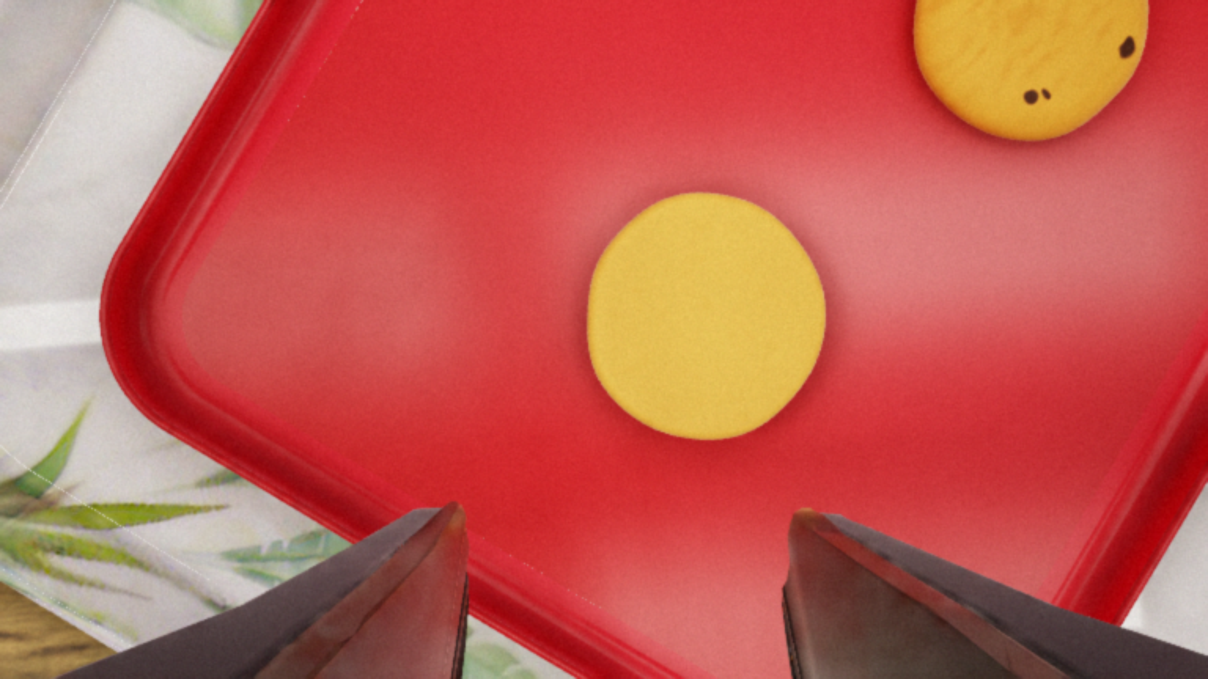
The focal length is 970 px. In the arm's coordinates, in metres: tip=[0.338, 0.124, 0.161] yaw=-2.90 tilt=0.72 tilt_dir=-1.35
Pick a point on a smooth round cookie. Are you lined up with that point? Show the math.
Smooth round cookie: at (686, 293)
Where the gripper would land if it went straight down: (607, 414)
Gap right in the image: about 0.014 m
Gap up in the image: about 0.022 m
Image right, in the arm's axes = (cos(yaw), sin(yaw)) = (cos(-2.90), sin(-2.90)) = (-0.971, -0.239)
Image up, in the arm's axes = (-sin(yaw), cos(yaw)) = (0.239, -0.971)
Move = gap right * image right + gap up * image up = 0.014 * (-0.971, -0.239) + 0.022 * (0.239, -0.971) = (-0.008, -0.025) m
New position = tip + move = (0.338, 0.124) + (-0.008, -0.025) = (0.330, 0.099) m
Length of the move = sqrt((-0.008)^2 + (-0.025)^2) = 0.026 m
Lined up (within 0.02 m)? 0.026 >= 0.02, so no
